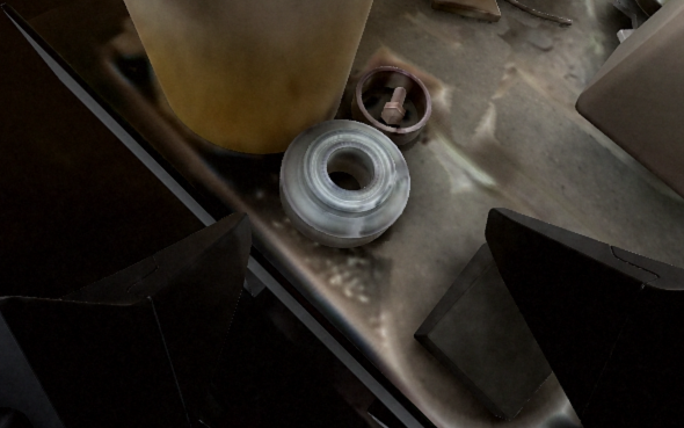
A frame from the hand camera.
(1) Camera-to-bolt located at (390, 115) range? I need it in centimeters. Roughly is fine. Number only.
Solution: 16
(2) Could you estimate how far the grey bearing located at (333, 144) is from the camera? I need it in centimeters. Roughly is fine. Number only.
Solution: 13
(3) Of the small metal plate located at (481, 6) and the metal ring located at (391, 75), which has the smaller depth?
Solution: metal ring
